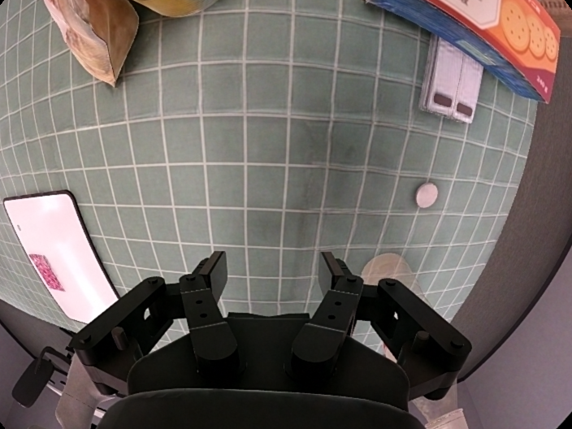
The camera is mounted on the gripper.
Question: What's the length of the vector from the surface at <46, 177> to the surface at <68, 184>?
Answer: Around 4.8 centimeters, point to point.

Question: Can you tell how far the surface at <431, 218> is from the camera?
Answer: Somewhere near 25.6 centimeters.

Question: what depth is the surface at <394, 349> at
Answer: I'd estimate 8.6 centimeters.

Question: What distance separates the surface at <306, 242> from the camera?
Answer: 26.2 centimeters or so.

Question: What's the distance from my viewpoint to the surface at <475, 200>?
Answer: Depth: 24.6 centimeters.

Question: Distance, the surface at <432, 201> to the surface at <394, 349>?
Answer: approx 20.4 centimeters

